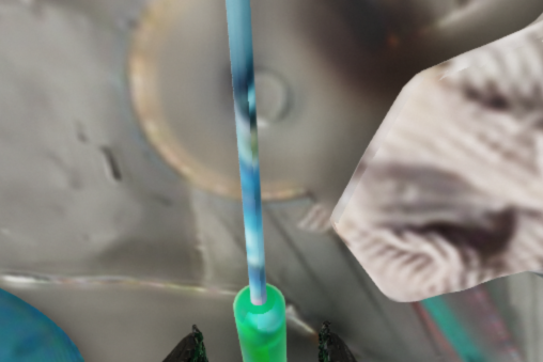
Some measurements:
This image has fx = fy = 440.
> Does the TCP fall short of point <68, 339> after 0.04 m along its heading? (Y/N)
N
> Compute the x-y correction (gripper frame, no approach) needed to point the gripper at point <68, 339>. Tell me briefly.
The gripper should go 0.078 m left and 0.020 m down.
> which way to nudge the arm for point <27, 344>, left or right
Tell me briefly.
The answer is left.
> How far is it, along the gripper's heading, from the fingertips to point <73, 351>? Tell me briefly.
0.020 m.
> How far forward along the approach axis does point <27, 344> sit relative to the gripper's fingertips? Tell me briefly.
Approximately 0.007 m.
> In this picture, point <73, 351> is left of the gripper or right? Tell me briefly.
That's left.
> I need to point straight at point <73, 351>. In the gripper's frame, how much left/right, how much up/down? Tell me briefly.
Shift 0.077 m left and 0.026 m down.
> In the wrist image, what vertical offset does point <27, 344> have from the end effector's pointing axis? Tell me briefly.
0.008 m down in the tool frame.
